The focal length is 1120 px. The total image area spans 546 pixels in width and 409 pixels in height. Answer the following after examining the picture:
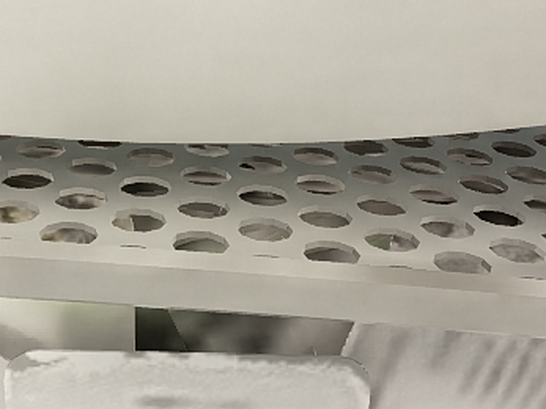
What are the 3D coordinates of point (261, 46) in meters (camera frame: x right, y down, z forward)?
(-0.002, -0.025, 0.176)

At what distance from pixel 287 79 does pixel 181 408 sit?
6.2cm

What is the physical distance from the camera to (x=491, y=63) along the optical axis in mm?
178

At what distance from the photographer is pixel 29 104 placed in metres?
0.180

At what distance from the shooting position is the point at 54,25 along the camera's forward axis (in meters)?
0.174

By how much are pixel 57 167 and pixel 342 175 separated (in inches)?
2.00

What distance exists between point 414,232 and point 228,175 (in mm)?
36

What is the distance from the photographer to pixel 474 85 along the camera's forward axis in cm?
17.9

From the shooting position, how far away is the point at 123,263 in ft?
0.508

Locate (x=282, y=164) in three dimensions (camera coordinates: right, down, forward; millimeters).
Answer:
(2, -7, 206)

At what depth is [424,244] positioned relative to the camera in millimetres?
179

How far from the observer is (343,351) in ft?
0.656

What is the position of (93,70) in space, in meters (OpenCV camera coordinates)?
(-0.029, -0.021, 0.177)

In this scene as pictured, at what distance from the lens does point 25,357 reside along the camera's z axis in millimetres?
192

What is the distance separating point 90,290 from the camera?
15.6cm
